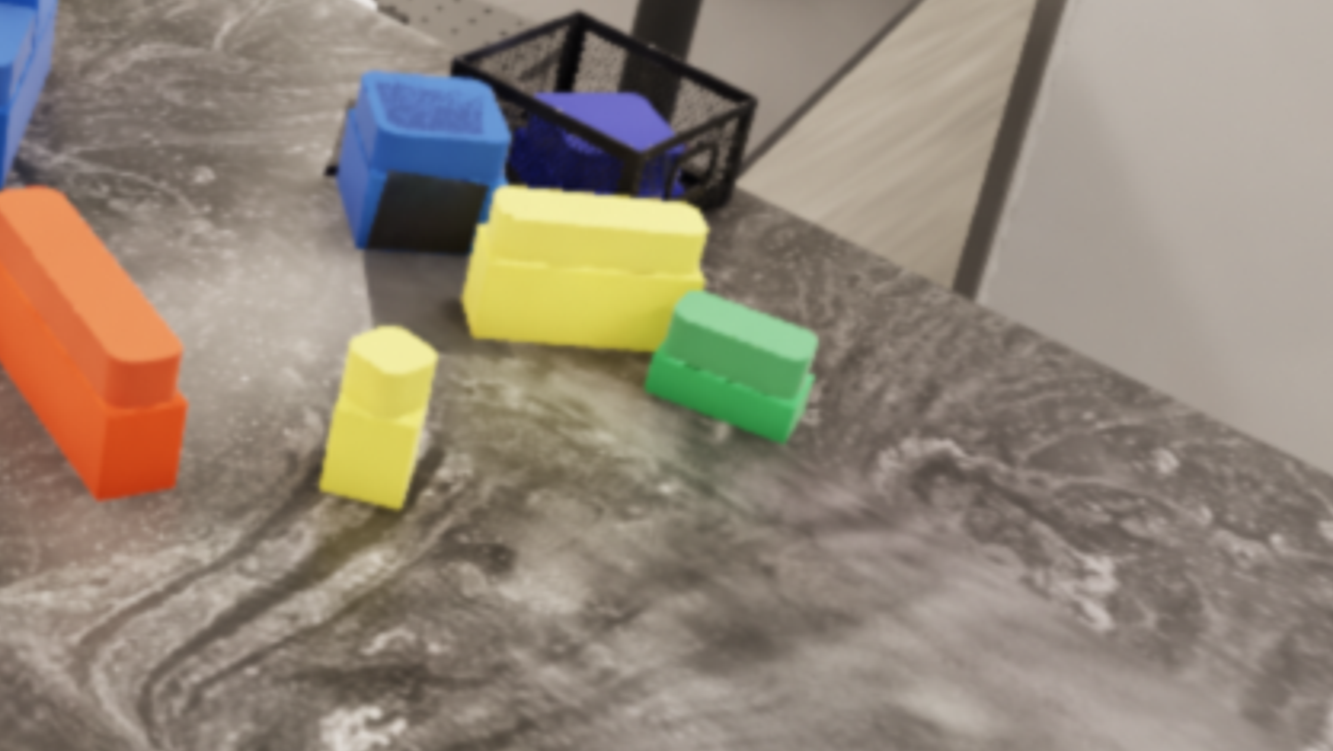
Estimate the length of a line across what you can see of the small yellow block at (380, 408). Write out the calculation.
Real span ≈ 6.6 cm
Endpoints: (361, 499), (397, 329)
Span in pixels = √((397 − 361)² + (499 − 329)²) = 174 px
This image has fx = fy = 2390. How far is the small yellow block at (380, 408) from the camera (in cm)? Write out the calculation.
Depth = focal length × real span ÷ span in pixels = 2390 × 6.6 ÷ 174 = 90.7 cm
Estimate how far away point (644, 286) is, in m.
1.014
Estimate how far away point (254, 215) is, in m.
1.064
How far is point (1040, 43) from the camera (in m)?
2.163
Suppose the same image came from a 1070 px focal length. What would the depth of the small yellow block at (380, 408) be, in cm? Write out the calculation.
Depth = focal length × real span ÷ span in pixels = 1070 × 6.6 ÷ 174 = 40.6 cm
